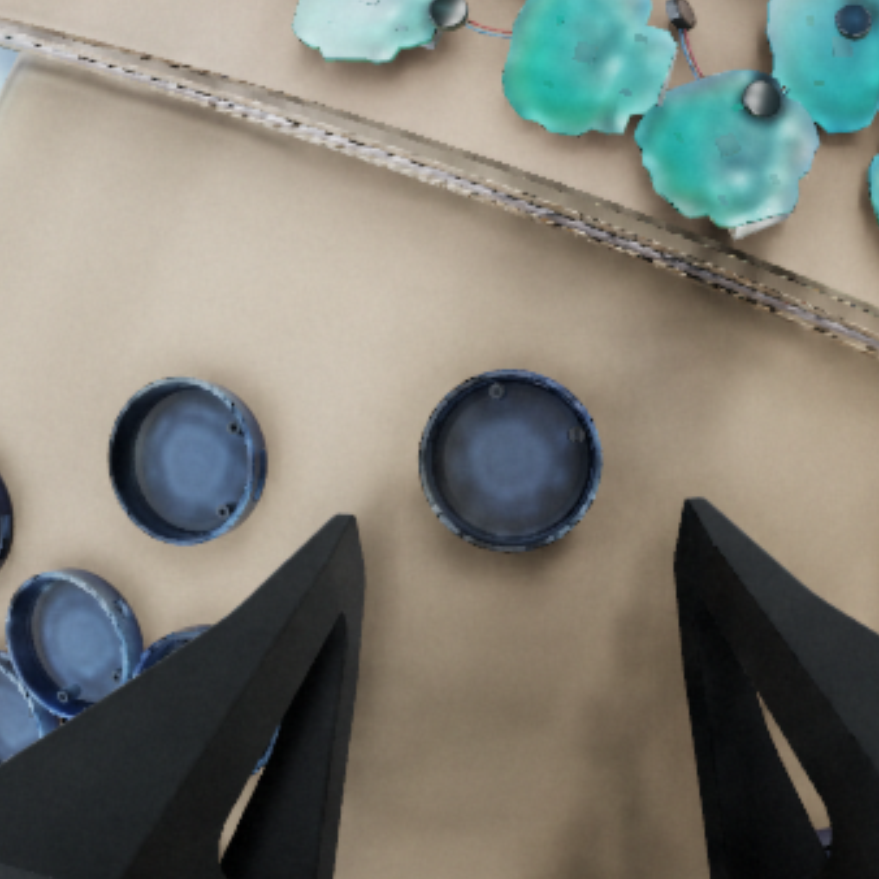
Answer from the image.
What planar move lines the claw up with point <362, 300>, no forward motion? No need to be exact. 3 centimeters left and 2 centimeters up in the gripper's frame.
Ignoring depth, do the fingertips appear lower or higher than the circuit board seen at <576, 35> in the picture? In the picture, the fingertips appear lower than the circuit board seen at <576, 35>.
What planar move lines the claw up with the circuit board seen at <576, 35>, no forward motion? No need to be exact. 1 centimeter right and 7 centimeters up in the gripper's frame.
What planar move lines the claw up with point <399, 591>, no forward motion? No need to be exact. 2 centimeters left and 2 centimeters down in the gripper's frame.
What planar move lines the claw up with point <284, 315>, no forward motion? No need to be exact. 4 centimeters left and 2 centimeters up in the gripper's frame.
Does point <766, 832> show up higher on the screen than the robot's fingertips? No.
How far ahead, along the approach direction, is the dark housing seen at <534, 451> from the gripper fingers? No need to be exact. About 2 centimeters, forward only.
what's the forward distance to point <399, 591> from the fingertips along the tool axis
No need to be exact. Around 1 centimeter forward.
